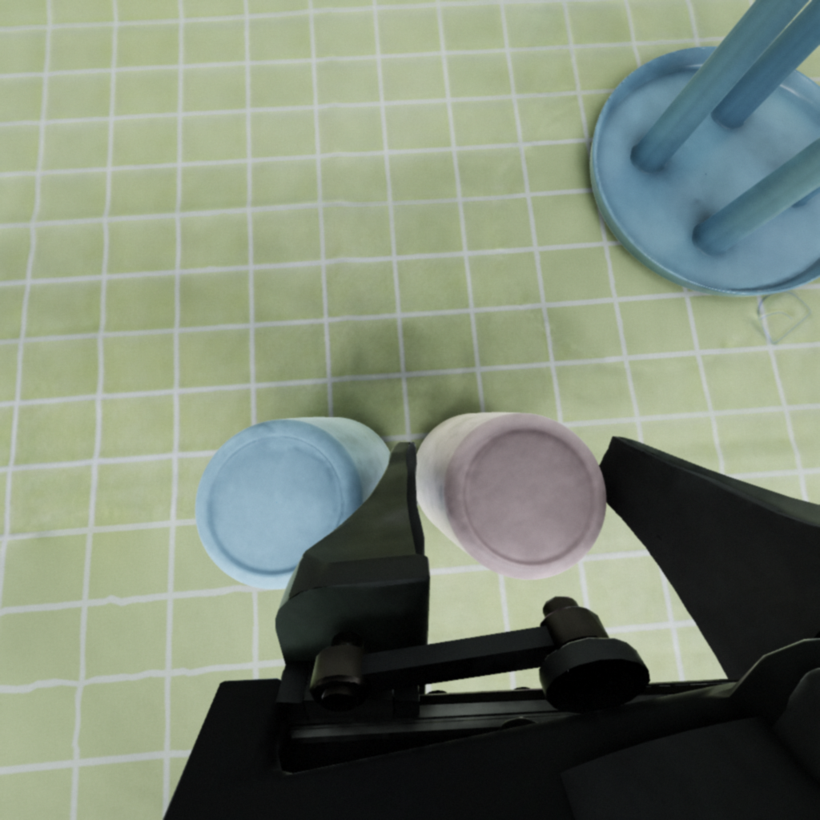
(1) Which way is the surface at 88,634 from the fingertips, left or right, and how far (inches)? Answer in JSON. Use signs: + is right.
Solution: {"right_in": -8.6}
(2) Which way is the surface at 445,299 from the fingertips, left or right, and how far (inches)? Answer in JSON. Positive means right.
Solution: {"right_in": -0.5}
(3) Which way is the surface at 596,584 from the fingertips, left or right, and how far (inches)? Answer in JSON. Count right as positive.
Solution: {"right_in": 2.7}
